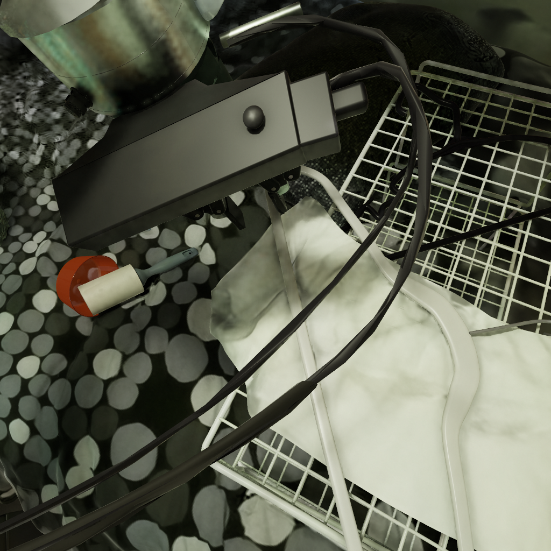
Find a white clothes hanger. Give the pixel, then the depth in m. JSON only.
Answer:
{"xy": [441, 308], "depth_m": 0.319}

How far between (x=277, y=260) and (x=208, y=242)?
0.440 m

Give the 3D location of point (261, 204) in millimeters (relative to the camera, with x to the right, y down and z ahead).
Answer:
(-30, -156, 817)

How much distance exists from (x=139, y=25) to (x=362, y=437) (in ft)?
0.950

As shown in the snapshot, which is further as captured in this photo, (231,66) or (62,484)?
(231,66)

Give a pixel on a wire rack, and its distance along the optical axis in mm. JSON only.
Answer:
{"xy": [318, 526], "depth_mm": 261}

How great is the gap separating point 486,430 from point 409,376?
6.7cm

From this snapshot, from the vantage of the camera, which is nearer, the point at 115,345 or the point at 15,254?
the point at 115,345

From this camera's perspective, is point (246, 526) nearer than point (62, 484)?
Yes

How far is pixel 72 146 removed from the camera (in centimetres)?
88.6

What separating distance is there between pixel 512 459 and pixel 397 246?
543 millimetres

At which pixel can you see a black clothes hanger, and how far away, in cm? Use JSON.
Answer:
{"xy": [459, 145], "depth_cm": 43.3}

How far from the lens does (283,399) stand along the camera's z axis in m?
0.138

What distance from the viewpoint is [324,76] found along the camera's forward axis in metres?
0.158

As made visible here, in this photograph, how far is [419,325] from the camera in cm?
32.0

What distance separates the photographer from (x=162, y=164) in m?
0.172

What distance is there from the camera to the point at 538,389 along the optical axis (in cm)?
29.3

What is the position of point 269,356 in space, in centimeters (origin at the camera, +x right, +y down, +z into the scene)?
(-0.3, 3.6, 16.5)

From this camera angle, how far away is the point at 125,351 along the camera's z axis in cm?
67.0

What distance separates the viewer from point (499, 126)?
89.8 centimetres
